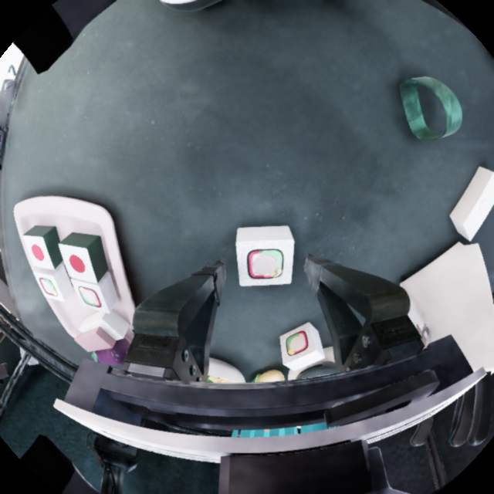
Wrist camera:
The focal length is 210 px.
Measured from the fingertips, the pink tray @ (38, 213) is 20.9 cm away.
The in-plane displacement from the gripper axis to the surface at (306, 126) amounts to 2.5 cm to the right and 8.7 cm up.
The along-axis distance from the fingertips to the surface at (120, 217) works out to 1.8 cm.
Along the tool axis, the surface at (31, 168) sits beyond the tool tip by 1.9 cm.
